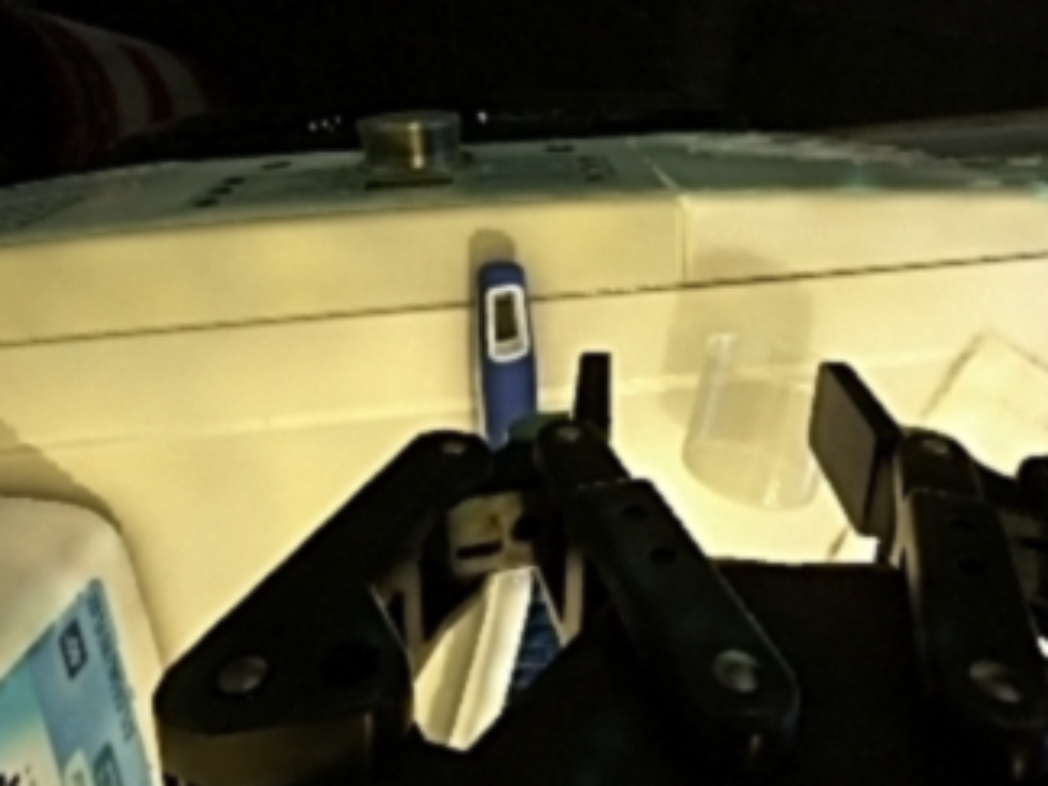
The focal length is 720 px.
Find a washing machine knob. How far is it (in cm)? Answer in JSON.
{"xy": [409, 147], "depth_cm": 35.3}
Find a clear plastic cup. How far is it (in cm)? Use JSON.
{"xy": [732, 402], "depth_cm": 29.3}
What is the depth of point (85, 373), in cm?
30.1
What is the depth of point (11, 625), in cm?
25.0
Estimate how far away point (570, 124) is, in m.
0.459
